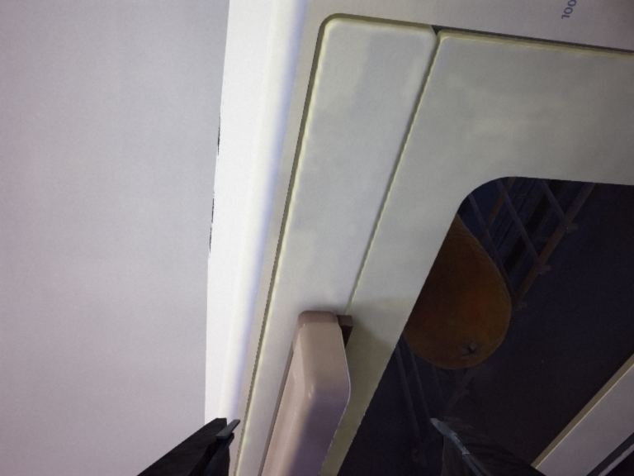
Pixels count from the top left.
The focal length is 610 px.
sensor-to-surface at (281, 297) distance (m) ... 0.16
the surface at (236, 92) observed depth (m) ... 0.22
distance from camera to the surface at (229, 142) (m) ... 0.25
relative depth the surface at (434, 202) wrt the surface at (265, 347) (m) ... -0.03
